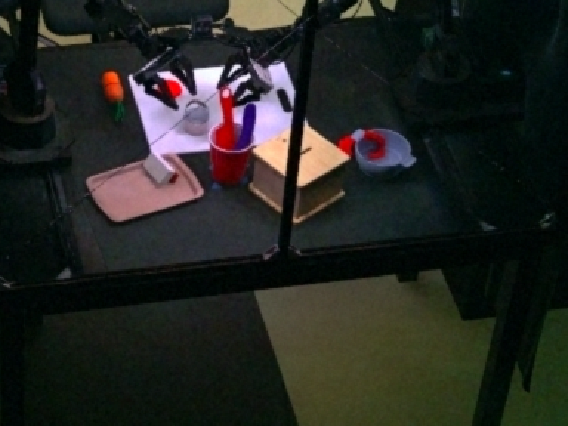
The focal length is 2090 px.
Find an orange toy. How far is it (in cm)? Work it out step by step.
Pixel: (114, 93)
Edges: (113, 84), (115, 119)
Size in the image = sqrt((115 - 113)^2 + (119 - 84)^2) = 35 px
Real size ≈ 8.2 cm
Depth = focal length * real size / size in the image = 2090 * 8.2 / 35 = 489.7 cm
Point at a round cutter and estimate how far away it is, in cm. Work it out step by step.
Pixel: (195, 116)
Edges: (196, 99), (196, 135)
Size in the image = 135 - 99 = 36 px
Real size ≈ 8.2 cm
Depth = focal length * real size / size in the image = 2090 * 8.2 / 36 = 476.1 cm
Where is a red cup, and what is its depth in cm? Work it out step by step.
Pixel: (232, 161)
Edges: (210, 150), (248, 157)
Size in the image = sqrt((248 - 210)^2 + (157 - 150)^2) = 39 px
Real size ≈ 8.2 cm
Depth = focal length * real size / size in the image = 2090 * 8.2 / 39 = 439.4 cm
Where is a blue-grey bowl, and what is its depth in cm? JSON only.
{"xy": [394, 163], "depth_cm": 454.5}
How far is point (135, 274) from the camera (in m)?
4.230
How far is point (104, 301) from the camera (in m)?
4.291
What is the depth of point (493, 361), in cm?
470.3
